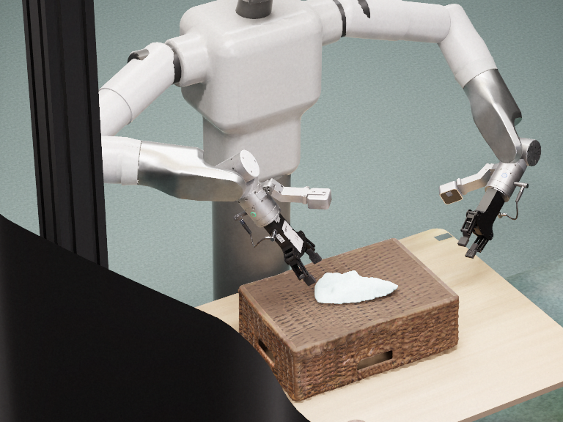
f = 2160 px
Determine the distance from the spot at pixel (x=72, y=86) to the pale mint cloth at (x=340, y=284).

About 1.97m apart.

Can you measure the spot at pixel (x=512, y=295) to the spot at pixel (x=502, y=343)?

That's roughly 0.18m.

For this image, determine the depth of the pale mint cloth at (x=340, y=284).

4.36m from the camera.

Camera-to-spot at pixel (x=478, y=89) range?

About 4.62m from the camera.

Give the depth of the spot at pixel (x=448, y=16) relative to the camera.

It's 4.65m away.

